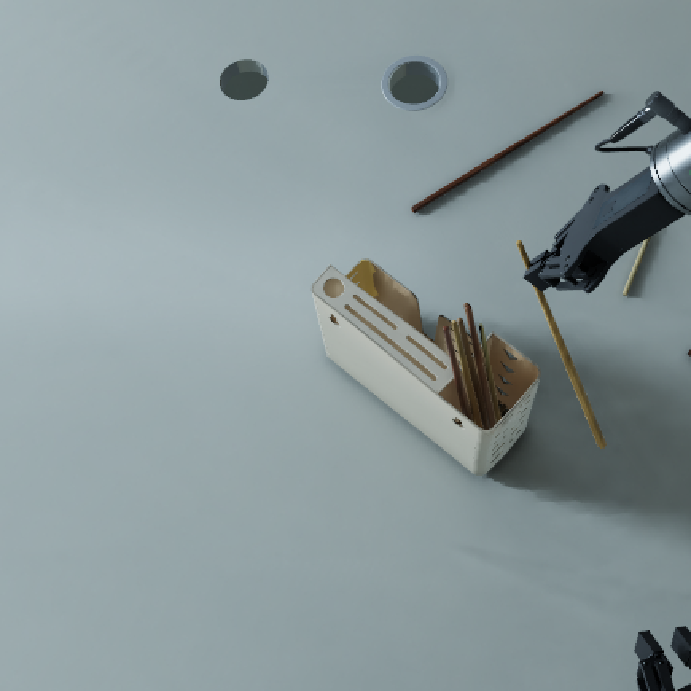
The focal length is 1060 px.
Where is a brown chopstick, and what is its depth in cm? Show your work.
Location: (419, 204)
Edges: (412, 210), (603, 91)
Apparent span = sqrt((603 - 412)^2 + (210 - 91)^2) = 225 px
Real span ≈ 25.0 cm
Distance from the camera = focal length * real span / apparent span = 1060 * 25.0 / 225 = 117.8 cm
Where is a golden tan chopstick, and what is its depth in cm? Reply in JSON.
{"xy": [569, 368], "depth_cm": 84.1}
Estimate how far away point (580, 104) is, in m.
1.157
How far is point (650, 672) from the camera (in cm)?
70.4
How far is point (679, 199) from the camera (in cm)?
64.5
